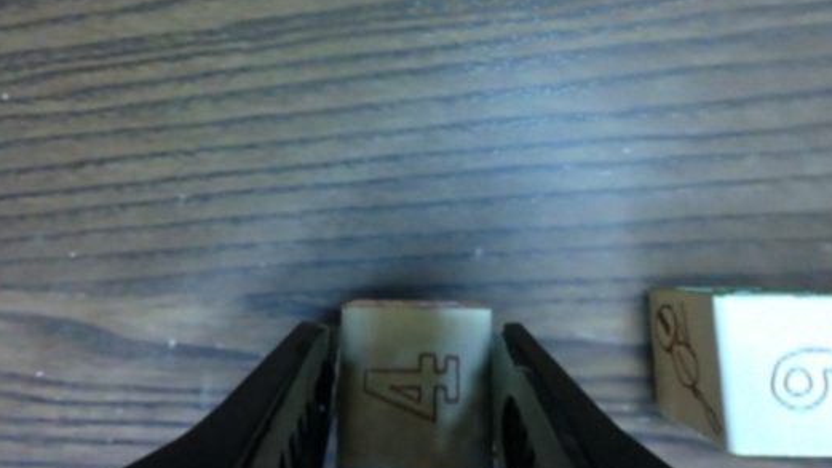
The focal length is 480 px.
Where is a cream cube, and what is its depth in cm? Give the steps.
Pixel: (446, 412)
Edge pixels: (338, 386), (493, 388)
Size in pixels = sqrt((493 - 338)**2 + (388 - 386)**2) = 155 px
Actual size ~ 2.9 cm
Distance from the camera = focal length * actual size / size in pixels = 480 * 2.9 / 155 = 9.0 cm
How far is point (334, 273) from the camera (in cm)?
12.7
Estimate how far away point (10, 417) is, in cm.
12.2
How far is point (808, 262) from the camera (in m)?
0.127
